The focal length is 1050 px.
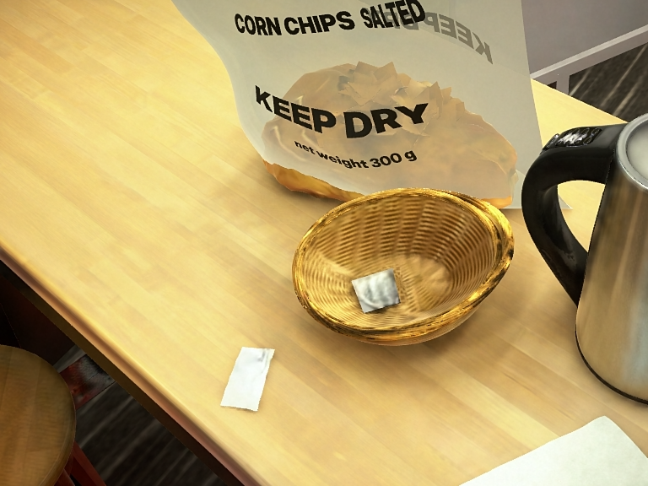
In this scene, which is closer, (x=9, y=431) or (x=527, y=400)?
(x=527, y=400)

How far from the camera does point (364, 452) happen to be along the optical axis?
0.900 meters

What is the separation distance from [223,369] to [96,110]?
46.8 cm

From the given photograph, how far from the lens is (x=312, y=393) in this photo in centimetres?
95.2

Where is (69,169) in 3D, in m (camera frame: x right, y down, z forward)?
(-0.297, -0.086, 1.227)

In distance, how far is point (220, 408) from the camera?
0.950m

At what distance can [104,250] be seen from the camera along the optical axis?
1.120 metres

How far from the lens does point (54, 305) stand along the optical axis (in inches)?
43.54

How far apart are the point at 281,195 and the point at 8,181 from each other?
328 mm

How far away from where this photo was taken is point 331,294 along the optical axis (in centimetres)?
98.9

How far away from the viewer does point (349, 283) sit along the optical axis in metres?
1.008

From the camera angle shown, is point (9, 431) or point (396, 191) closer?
point (396, 191)

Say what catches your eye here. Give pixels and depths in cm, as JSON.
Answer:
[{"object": "small packet", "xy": [385, 290], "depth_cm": 98.6}, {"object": "wicker basket", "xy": [404, 234], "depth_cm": 102.6}, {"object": "small white rectangular sheet", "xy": [241, 396], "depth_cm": 95.4}]

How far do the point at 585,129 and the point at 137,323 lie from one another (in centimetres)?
46.8

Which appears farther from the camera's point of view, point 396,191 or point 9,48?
point 9,48

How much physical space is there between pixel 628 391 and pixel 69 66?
849 mm

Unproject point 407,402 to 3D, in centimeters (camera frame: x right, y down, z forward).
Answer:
(7.4, 14.1, 93.4)

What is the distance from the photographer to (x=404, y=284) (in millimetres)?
993
